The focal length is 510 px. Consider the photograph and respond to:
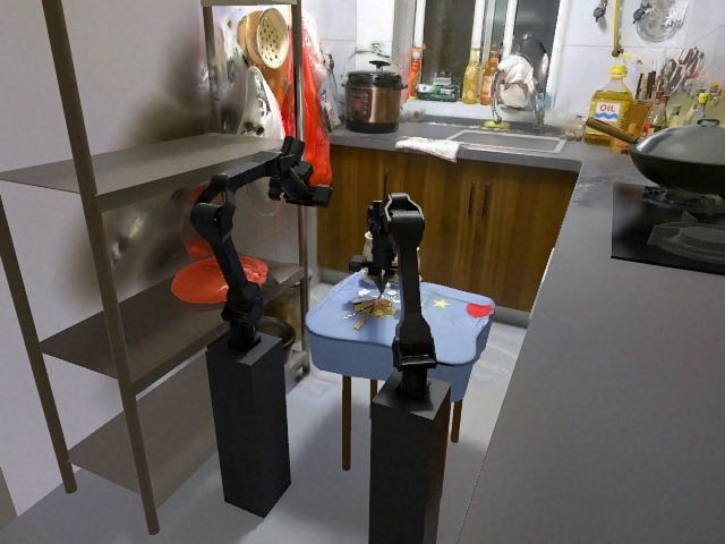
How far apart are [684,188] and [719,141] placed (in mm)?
137

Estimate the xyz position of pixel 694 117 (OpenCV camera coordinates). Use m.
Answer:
(1.255, -0.584, 1.934)

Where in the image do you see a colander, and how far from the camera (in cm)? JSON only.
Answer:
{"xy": [270, 19], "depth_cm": 191.1}

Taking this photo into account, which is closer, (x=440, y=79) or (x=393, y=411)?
(x=393, y=411)

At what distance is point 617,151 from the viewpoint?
2.175 meters

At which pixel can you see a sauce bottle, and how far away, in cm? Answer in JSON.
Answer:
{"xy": [662, 113], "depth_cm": 204.4}

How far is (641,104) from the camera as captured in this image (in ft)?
7.214

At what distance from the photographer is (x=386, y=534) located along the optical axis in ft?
4.110

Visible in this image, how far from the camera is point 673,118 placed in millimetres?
1995

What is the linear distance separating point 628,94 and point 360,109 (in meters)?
1.181

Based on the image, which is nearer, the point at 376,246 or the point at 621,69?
the point at 376,246

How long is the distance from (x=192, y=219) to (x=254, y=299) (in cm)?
26.4

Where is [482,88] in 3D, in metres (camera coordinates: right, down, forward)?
(0.629, -0.963, 2.699)

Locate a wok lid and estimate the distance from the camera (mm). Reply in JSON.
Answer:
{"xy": [680, 145], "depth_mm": 1329}

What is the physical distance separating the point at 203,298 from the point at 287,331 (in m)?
0.471

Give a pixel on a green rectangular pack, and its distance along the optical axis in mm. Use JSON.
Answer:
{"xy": [433, 91], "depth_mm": 2813}

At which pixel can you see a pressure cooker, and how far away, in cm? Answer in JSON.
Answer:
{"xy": [374, 111], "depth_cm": 243.5}

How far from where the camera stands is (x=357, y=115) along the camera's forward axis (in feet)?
8.076

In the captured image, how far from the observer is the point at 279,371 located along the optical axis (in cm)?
137.3

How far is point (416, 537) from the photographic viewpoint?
121.4 centimetres

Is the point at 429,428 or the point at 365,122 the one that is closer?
the point at 429,428

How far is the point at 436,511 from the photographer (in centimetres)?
130.7
